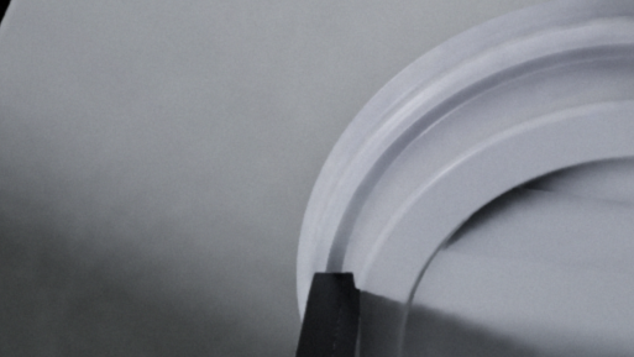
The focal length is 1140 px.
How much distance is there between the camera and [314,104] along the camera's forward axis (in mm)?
243

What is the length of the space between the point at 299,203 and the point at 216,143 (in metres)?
0.02

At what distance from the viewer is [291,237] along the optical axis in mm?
258

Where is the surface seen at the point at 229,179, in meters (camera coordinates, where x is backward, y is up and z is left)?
(-0.252, 0.000, 0.019)

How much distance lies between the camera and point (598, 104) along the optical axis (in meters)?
0.14

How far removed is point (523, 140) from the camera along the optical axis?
141 millimetres

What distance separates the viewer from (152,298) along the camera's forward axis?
26.8 cm

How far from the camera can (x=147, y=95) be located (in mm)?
244

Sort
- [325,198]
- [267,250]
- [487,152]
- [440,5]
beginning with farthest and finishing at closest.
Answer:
[267,250]
[440,5]
[325,198]
[487,152]

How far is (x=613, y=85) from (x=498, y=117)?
0.049 feet

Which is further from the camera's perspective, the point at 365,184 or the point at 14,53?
the point at 14,53

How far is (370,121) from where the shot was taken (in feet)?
0.52

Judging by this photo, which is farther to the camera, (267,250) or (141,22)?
(267,250)

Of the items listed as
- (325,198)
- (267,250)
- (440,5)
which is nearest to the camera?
(325,198)

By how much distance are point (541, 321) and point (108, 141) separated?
0.411 ft

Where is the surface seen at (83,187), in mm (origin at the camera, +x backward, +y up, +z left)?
(-256, -2, 52)

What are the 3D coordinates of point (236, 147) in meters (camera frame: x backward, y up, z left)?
(-0.249, 0.007, 0.017)

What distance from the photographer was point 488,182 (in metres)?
0.14

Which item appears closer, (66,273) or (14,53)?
(14,53)

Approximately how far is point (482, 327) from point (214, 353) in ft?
0.43

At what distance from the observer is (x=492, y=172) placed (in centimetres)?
14.3

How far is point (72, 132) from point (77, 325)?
0.166ft
